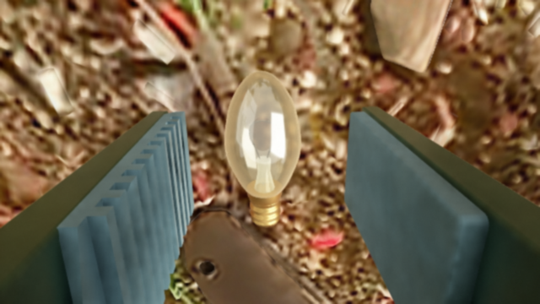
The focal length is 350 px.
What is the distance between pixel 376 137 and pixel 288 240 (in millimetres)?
68

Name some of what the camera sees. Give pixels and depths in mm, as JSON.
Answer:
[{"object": "small clear glass bulb", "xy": [257, 136], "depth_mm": 86}]

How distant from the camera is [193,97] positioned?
0.334 feet

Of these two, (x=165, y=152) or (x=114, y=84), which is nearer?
(x=165, y=152)

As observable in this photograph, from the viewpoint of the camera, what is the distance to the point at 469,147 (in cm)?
11.0

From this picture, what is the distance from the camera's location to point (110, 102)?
10.1 cm

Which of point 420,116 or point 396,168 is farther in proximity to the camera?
point 420,116

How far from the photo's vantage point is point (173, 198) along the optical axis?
6.7 cm

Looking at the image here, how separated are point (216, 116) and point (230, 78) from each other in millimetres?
12

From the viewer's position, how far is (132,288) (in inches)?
1.74

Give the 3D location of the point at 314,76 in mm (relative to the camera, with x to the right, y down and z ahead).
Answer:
(13, -22, 101)

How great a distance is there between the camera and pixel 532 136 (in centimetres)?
10.9

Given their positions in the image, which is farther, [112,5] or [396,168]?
[112,5]

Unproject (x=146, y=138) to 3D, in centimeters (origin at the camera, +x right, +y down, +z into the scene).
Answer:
(-2.1, -0.2, 6.0)

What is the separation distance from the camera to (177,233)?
2.76 inches

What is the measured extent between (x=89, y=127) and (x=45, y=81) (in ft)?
0.053

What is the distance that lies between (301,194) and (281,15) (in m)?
0.054

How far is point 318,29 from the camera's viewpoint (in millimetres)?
96
